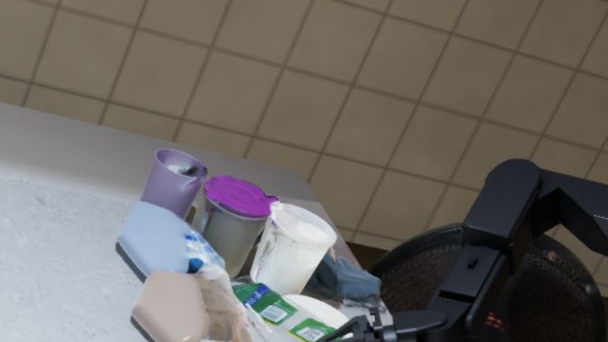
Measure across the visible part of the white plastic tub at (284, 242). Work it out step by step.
Real span ≈ 10.3 cm
Edges: (261, 240), (320, 260)
Apparent span = sqrt((320 - 261)^2 + (260 - 240)^2) = 62 px
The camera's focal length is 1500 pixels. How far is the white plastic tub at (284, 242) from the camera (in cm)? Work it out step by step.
Depth = focal length * real span / apparent span = 1500 * 10.3 / 62 = 249.2 cm
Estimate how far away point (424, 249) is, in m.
2.705
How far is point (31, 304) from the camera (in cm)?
214.7
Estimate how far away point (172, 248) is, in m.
2.323
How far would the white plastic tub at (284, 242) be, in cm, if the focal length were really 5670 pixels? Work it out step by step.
Depth = focal length * real span / apparent span = 5670 * 10.3 / 62 = 942.0 cm
